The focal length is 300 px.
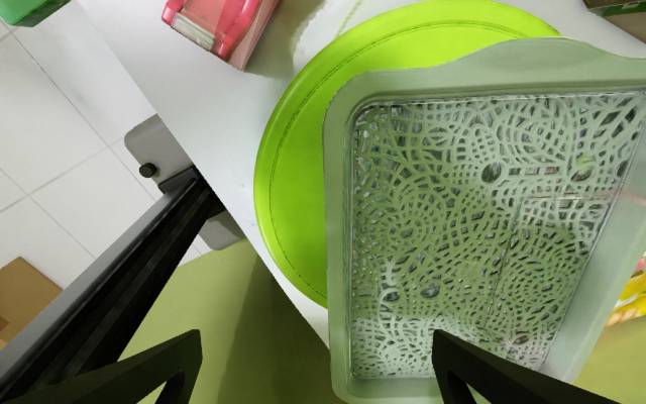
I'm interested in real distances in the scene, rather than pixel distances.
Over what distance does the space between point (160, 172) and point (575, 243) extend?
0.983 metres

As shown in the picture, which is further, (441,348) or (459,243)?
(459,243)

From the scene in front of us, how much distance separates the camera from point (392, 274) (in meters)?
0.198

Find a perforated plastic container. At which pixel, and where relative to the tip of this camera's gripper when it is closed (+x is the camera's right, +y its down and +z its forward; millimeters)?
[583, 314], offset (180, 22, 90)

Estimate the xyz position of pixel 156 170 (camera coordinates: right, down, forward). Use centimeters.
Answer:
(-49.8, -9.5, 91.4)

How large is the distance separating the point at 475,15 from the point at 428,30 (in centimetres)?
3.4

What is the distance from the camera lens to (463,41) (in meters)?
0.222

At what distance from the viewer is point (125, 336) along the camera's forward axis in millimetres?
448

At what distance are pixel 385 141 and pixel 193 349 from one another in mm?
199

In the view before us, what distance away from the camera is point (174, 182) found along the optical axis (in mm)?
846

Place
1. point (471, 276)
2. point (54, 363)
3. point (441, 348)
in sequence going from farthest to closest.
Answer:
point (54, 363)
point (471, 276)
point (441, 348)

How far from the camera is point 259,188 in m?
0.270

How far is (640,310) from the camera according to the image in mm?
370

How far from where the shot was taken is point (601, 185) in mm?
173

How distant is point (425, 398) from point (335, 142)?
217 mm

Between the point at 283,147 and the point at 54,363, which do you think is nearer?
the point at 283,147

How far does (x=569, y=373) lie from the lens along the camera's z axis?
22.8 centimetres

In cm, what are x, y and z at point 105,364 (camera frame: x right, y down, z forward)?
(-29.0, 21.6, 40.6)
